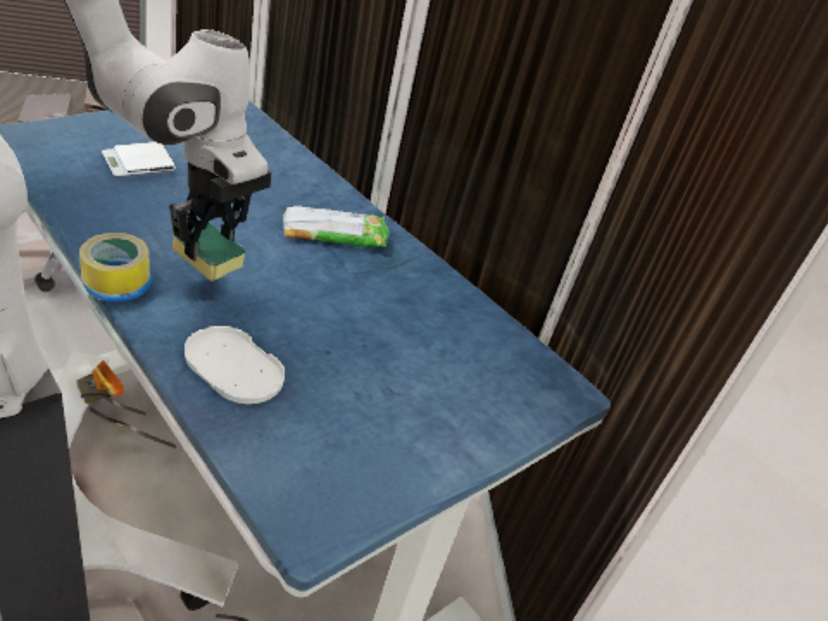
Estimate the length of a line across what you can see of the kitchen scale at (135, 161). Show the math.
True size ≈ 12.0 cm
Edge pixels: (107, 163), (168, 156)
Size in pixels = √((168 - 107)² + (163 - 156)²) = 61 px
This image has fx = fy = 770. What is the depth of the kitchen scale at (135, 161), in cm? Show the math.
Distance = focal length · true size / size in pixels = 770 · 12.0 / 61 = 151.5 cm
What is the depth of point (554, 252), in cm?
150.1
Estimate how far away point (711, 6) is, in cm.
109.3
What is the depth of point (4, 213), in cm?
79.2
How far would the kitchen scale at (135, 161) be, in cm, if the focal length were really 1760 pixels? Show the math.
Distance = focal length · true size / size in pixels = 1760 · 12.0 / 61 = 346.2 cm
